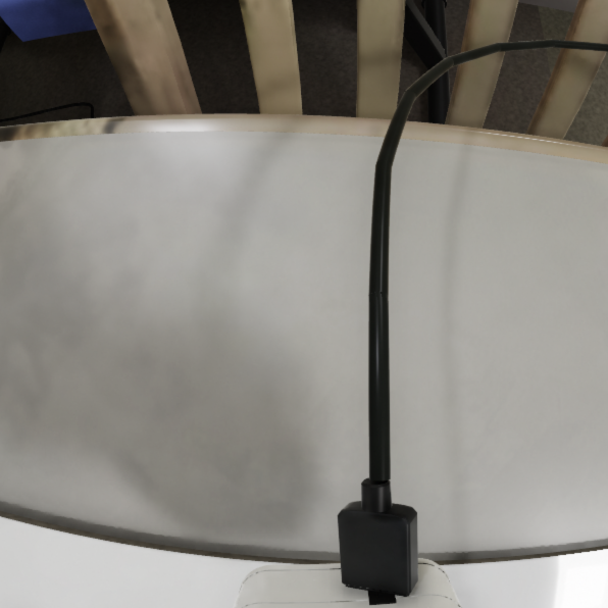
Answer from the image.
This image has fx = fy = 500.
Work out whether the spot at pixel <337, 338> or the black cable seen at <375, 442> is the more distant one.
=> spot at pixel <337, 338>
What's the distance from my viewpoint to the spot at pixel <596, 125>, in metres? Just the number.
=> 0.952
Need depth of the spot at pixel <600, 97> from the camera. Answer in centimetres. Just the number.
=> 96.3
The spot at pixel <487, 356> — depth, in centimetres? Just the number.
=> 16.1
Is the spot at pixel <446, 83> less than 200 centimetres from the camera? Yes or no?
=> yes
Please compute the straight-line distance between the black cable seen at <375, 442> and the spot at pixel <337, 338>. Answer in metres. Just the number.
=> 0.083
